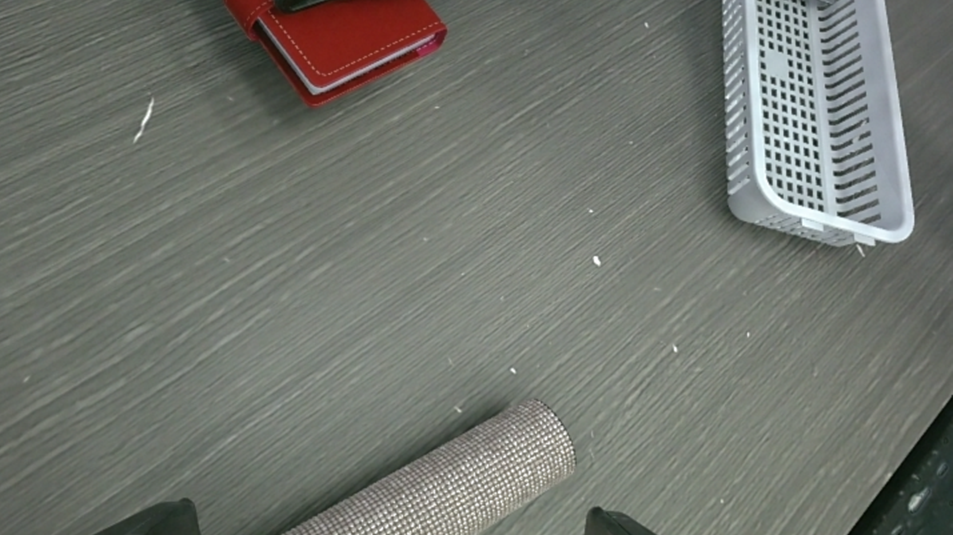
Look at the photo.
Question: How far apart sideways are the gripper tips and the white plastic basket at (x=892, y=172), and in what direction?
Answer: 27.7 cm to the right

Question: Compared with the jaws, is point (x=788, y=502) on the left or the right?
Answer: Right

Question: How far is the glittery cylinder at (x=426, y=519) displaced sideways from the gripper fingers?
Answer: 0.4 cm to the right

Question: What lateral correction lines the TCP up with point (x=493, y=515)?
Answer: 3.1 cm to the right

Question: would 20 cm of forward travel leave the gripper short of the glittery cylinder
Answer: No

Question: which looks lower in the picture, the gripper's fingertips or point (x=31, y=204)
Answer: The gripper's fingertips

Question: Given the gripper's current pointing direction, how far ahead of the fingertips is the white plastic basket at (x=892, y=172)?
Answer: ~29.0 cm

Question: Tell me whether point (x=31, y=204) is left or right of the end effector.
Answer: Left

